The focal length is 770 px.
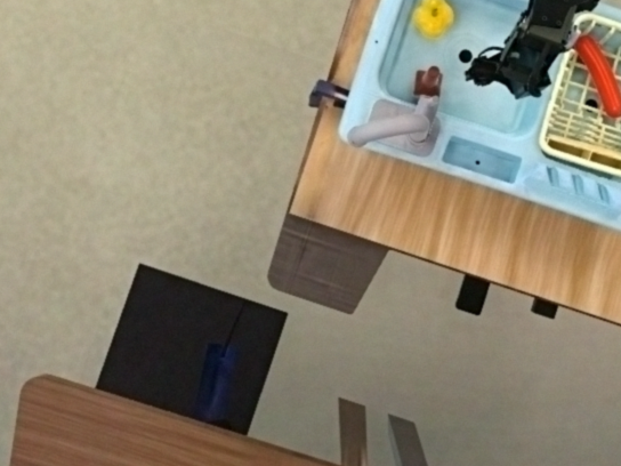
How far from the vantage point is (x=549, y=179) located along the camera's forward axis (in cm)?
93.3

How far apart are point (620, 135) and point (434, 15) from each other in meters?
0.29

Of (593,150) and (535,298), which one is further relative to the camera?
(535,298)

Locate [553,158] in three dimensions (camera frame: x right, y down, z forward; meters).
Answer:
(0.319, -0.098, 0.986)

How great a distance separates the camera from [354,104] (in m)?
0.95

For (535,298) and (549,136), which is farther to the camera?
(535,298)

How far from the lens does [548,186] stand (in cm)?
92.3

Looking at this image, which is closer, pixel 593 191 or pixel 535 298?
pixel 593 191

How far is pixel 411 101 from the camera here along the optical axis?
99.9cm

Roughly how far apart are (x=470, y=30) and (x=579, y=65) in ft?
0.49

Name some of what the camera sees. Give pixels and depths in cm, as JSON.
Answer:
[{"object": "red toy food", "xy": [614, 102], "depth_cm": 94.6}, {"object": "grey toy faucet spout", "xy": [408, 123], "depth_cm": 78.7}, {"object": "yellow dish rack", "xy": [554, 146], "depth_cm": 96.6}, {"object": "yellow pepper", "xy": [435, 6], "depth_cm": 93.9}]

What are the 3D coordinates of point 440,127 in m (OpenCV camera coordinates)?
(0.160, -0.130, 0.931)

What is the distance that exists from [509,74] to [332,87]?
0.32 m

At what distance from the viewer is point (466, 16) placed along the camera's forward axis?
0.99 m

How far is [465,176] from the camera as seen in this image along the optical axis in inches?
37.05

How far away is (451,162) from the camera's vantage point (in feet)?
3.21

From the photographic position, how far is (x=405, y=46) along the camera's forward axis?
100.0cm

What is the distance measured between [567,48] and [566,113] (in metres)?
0.30
